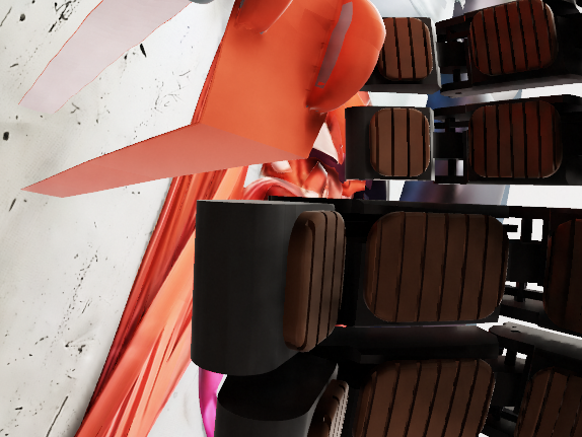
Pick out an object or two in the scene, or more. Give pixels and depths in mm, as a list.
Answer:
- orange fabric strip (267, 79): 105 mm

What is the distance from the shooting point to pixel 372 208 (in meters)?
0.070

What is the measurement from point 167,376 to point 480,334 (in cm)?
44.6

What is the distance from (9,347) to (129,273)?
0.492 feet

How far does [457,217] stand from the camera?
68 millimetres

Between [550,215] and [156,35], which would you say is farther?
[156,35]

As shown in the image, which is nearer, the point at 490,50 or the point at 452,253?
the point at 452,253

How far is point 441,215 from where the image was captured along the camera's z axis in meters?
0.068

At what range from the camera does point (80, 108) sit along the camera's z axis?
1.272 ft

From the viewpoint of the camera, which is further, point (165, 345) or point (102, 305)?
point (165, 345)

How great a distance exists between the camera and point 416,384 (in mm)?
69

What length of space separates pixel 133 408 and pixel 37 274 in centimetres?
18.2

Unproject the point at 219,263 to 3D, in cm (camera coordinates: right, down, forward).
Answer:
(-0.8, 0.5, 4.7)

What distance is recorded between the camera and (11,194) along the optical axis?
34.8 cm

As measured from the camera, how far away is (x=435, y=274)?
0.069 m

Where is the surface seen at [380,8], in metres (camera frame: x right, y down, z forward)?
(0.184, -0.392, 0.765)

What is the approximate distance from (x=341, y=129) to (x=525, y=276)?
1.697 ft

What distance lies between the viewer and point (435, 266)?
2.69 inches
